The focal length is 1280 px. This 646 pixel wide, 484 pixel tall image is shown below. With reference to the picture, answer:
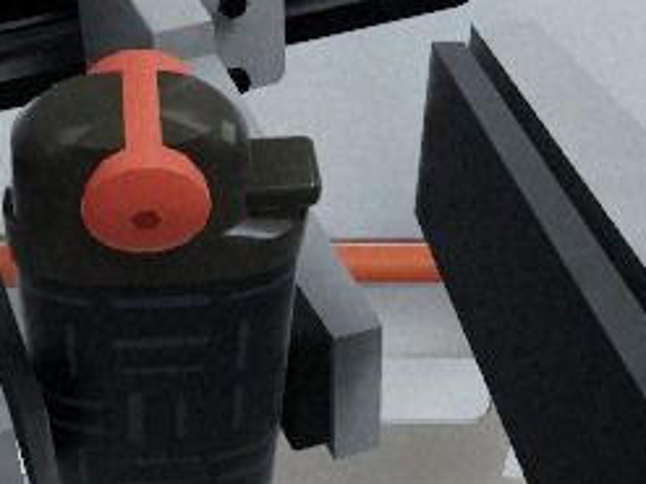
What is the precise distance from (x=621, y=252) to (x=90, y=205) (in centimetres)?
3.4

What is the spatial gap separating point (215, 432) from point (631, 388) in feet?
0.19

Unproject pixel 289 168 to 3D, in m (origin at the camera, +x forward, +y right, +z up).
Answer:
(0.086, -0.002, 0.005)

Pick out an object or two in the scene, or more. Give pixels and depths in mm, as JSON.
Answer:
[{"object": "black cylinder", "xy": [163, 482], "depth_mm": 108}]

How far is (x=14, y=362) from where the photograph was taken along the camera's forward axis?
3.89 inches

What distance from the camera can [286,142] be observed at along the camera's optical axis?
0.286 ft

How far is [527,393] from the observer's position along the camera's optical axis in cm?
6.3

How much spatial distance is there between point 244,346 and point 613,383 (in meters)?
0.05

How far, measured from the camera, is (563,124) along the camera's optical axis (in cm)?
6.9

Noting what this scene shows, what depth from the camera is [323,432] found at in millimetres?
107

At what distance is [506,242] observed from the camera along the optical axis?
0.216 feet

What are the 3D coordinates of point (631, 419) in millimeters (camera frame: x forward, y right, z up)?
(50, 11, -6)

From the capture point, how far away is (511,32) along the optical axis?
0.08 metres

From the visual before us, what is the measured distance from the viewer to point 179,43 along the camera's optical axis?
0.13 meters

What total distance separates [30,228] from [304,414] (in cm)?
3.2
